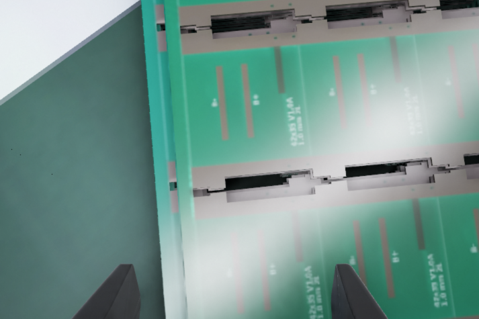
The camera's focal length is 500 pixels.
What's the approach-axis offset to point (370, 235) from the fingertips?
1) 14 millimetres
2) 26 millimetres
2
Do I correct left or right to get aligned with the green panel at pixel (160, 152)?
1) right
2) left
2
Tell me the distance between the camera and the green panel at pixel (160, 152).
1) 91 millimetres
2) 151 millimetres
2
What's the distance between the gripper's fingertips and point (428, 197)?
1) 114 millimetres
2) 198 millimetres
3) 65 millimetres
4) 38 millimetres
3
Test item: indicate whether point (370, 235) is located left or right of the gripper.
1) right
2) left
1
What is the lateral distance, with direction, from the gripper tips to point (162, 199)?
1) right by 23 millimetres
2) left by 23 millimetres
2
